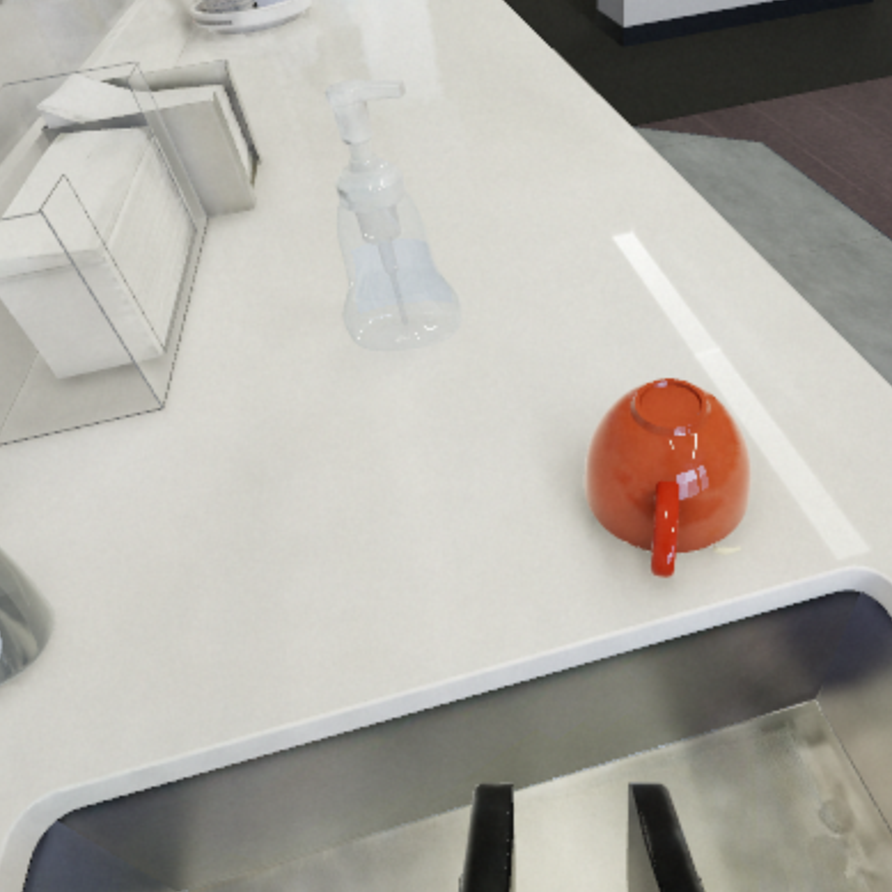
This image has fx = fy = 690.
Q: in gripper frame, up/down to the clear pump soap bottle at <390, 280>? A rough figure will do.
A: 0.14 m up
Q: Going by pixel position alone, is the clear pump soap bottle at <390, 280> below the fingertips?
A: no
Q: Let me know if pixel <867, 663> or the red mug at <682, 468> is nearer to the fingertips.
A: the red mug at <682, 468>
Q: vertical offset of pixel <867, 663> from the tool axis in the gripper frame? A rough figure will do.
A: 0.08 m down
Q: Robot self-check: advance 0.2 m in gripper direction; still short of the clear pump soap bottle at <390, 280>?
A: yes
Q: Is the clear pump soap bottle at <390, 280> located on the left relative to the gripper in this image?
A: yes
